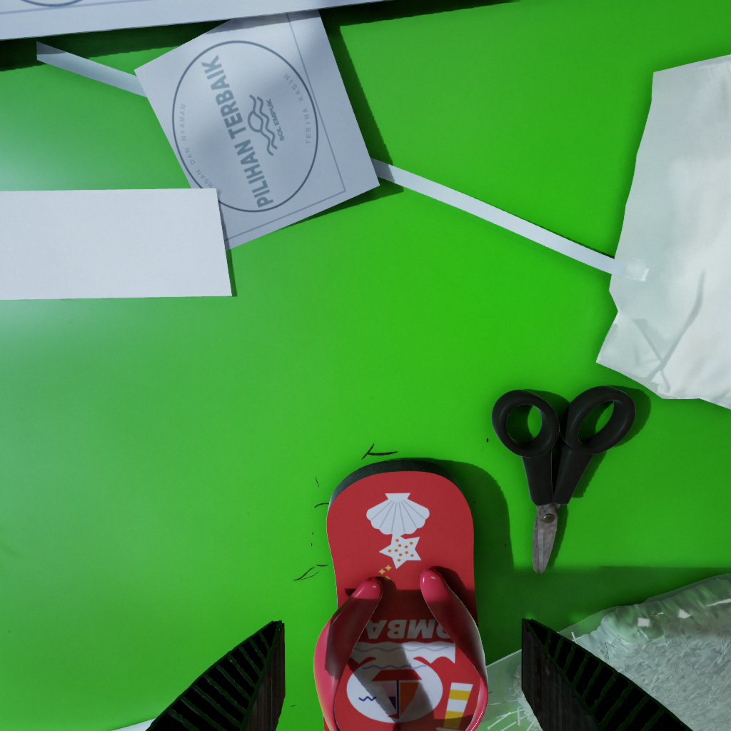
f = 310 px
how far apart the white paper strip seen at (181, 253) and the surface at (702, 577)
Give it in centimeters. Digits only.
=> 28.2
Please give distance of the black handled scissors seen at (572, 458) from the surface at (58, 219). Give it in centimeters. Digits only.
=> 21.3
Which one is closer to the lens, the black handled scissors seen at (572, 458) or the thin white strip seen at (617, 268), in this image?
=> thin white strip
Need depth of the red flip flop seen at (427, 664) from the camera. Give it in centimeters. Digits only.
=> 14.6
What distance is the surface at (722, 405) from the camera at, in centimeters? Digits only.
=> 12.7
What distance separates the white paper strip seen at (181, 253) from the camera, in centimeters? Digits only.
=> 11.3
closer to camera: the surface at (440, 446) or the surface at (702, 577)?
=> surface at (440, 446)
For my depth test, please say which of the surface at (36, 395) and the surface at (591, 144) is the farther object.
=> surface at (36, 395)
